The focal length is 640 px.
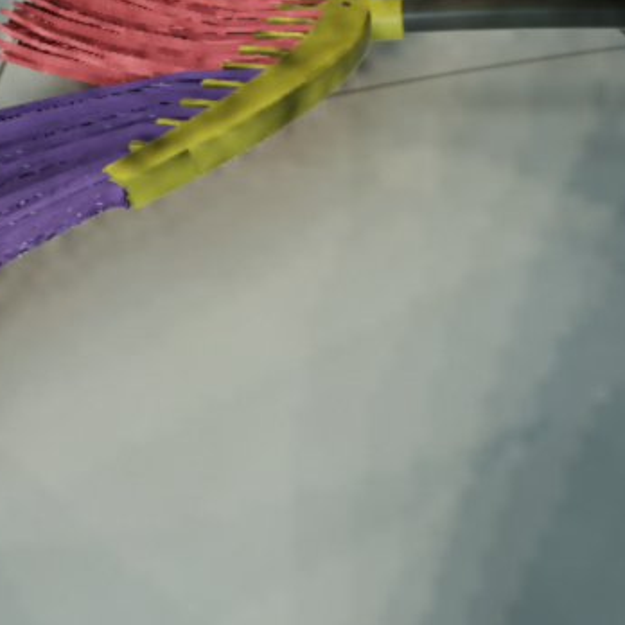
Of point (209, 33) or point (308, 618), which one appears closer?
point (308, 618)

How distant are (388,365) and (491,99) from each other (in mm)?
165

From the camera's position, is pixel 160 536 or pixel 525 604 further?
pixel 160 536

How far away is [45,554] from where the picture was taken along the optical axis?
0.181m

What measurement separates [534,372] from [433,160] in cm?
11.6

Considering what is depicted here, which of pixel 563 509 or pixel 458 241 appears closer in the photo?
pixel 563 509

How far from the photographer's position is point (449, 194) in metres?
0.258

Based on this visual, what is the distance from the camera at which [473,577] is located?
0.162 metres

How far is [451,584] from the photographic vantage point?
16.2 centimetres

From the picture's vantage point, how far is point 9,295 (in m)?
0.252

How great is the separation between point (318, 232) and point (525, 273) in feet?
0.270

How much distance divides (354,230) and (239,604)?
0.481ft

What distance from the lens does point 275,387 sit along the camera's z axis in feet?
0.691

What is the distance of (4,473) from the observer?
20.0 cm

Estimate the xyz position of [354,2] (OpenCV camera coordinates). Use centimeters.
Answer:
(1.6, -14.3, 27.2)

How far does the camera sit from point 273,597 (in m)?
0.167

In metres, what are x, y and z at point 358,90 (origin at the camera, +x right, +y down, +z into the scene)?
(0.022, -0.114, 0.316)
